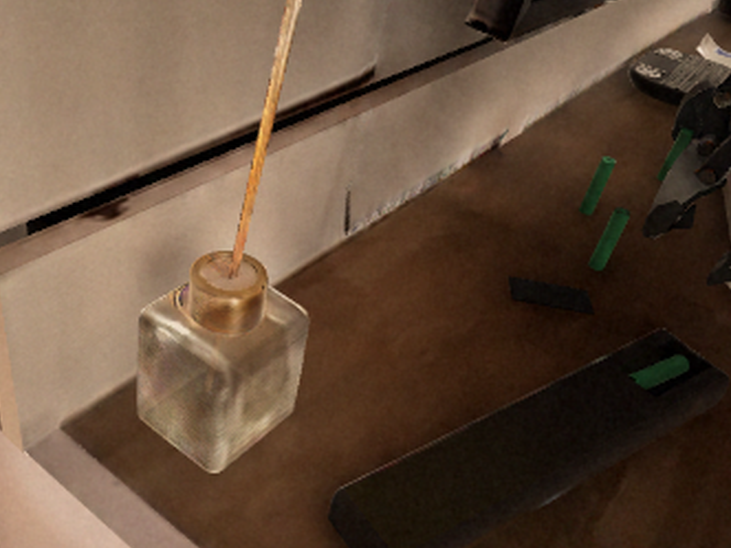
**Quick one: is the glass reed diffuser bottle under 20 centimeters wide? (Y/N)**
Y

**Estimate the distance from the camera to the glass reed diffuser bottle. Measure in cm.**
27.8 centimeters

